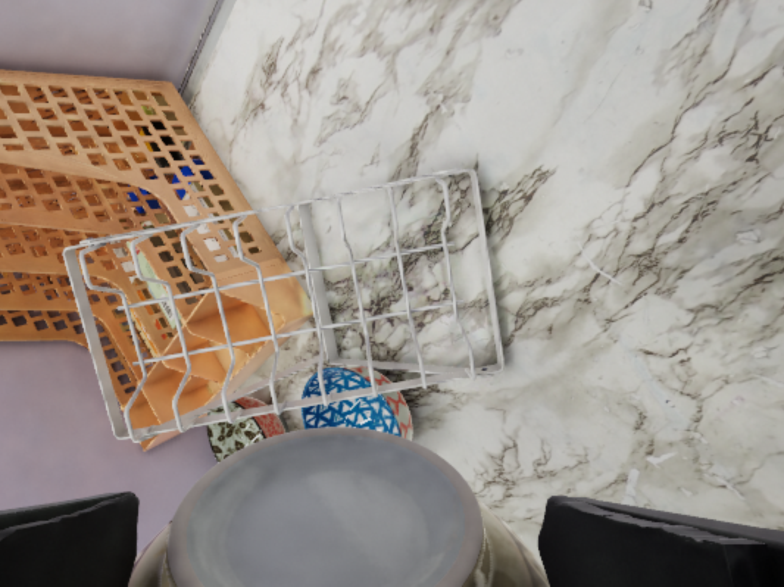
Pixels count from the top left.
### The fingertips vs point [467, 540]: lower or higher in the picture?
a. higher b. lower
a

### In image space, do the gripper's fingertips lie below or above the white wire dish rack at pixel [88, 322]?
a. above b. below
b

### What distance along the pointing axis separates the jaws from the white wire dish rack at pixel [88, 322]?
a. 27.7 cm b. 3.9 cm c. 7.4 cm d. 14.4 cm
a

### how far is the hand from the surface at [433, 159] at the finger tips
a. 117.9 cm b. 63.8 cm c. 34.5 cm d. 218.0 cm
c

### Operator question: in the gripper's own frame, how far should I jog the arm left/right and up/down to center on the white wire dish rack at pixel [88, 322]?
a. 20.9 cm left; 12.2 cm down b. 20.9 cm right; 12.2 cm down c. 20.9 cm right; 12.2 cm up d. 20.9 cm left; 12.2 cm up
a

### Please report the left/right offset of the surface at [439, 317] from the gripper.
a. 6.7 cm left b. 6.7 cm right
b

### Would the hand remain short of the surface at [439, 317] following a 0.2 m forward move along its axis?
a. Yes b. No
a

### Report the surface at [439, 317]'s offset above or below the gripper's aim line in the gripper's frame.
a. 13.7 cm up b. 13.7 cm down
b

